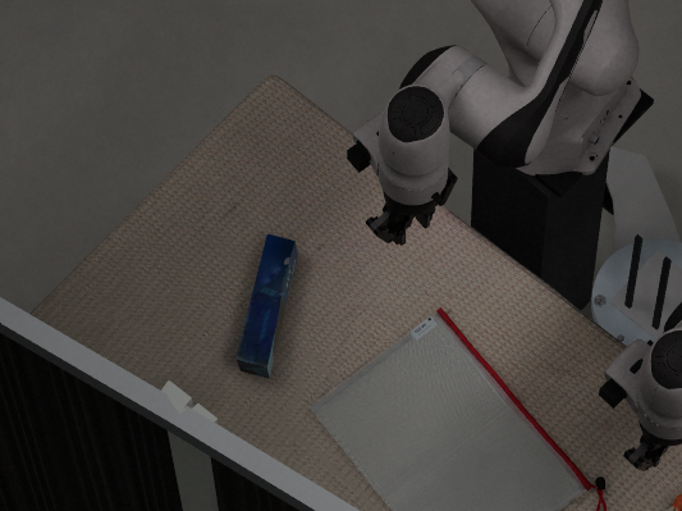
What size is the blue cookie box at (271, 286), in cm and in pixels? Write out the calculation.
Real size ~ 19.7 cm
Endpoints: (251, 373), (283, 238)
Size in pixels = sqrt((283 - 251)**2 + (373 - 238)**2) = 139 px
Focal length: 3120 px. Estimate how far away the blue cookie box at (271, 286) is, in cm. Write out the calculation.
Depth = focal length * real size / size in pixels = 3120 * 19.7 / 139 = 442.2 cm
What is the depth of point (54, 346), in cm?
319.7
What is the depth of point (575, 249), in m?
4.738
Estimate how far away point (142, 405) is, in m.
3.174
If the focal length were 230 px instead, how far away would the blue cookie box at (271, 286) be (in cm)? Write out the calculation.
Depth = focal length * real size / size in pixels = 230 * 19.7 / 139 = 32.6 cm
